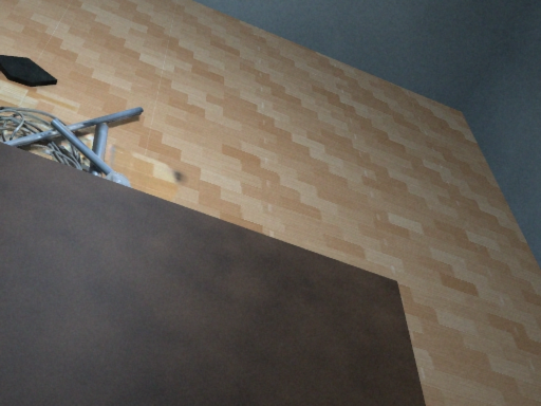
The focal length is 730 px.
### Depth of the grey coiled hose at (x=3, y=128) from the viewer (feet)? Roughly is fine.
around 7ft

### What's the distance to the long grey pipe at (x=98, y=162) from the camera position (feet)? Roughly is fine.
around 7ft

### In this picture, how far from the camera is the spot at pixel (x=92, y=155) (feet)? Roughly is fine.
around 7ft

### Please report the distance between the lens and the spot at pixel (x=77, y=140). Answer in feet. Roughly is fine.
around 7ft

